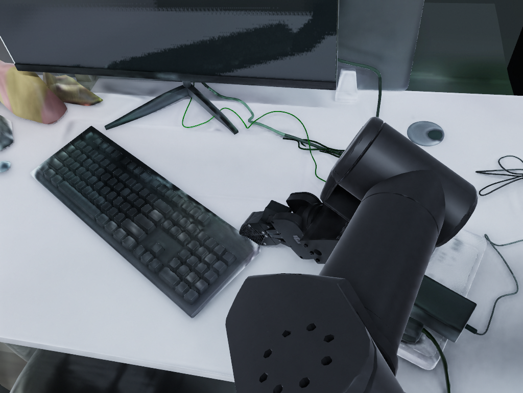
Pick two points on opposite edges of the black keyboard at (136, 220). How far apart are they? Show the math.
Physical span ≈ 14.8 cm
Edge pixels: (112, 248), (171, 182)
Apparent span = √((171 - 112)² + (248 - 182)²) = 89 px
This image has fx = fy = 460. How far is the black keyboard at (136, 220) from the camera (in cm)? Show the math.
Depth = focal length × physical span / apparent span = 460 × 14.8 / 89 = 76.5 cm
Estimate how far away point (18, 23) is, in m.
0.834
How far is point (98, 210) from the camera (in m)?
0.786
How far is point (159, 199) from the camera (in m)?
0.780
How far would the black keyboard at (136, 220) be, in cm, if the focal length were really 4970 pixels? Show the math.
Depth = focal length × physical span / apparent span = 4970 × 14.8 / 89 = 826.5 cm
